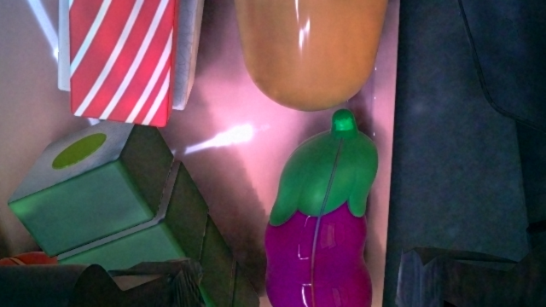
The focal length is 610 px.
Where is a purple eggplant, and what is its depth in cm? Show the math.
Location: (309, 270)
Edges: (273, 206), (365, 210)
Apparent span = sqrt((365 - 273)^2 + (210 - 206)^2) = 92 px
Real span: about 2.9 cm
Depth = focal length * real span / apparent span = 610 * 2.9 / 92 = 19.2 cm
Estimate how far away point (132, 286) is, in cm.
10.4
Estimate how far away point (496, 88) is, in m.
0.184
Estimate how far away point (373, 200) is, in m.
0.202
